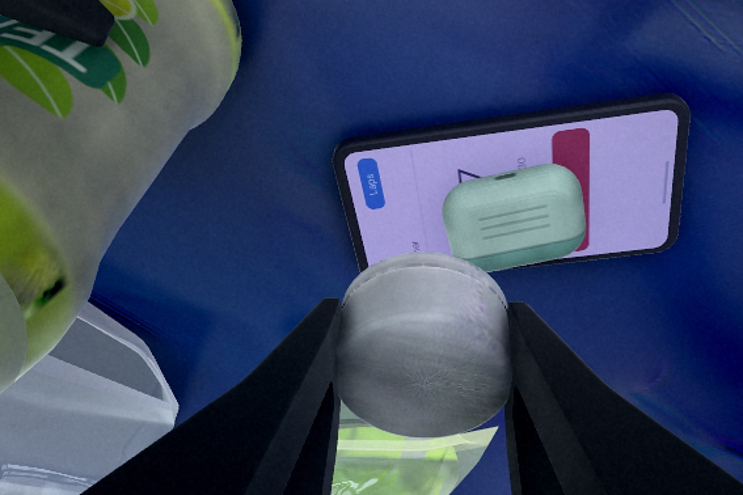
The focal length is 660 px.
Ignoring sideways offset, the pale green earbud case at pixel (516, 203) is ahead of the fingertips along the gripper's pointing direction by 15.0 cm.
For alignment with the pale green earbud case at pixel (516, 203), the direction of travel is right.
